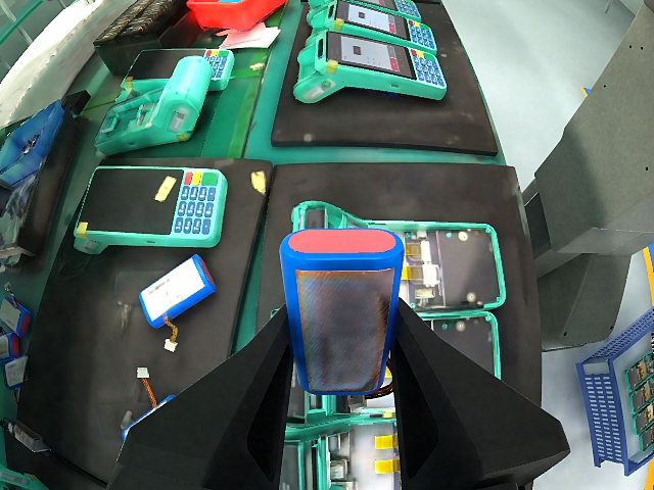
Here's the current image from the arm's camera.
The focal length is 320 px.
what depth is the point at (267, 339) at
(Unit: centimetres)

around 8.4 cm

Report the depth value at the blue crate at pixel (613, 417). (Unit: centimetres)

around 53.8 cm

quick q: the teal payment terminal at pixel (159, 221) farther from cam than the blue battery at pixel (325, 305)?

yes

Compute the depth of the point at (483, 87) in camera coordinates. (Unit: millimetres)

around 1375 mm

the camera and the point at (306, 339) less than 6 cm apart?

no

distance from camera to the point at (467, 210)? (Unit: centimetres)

around 27.6 cm

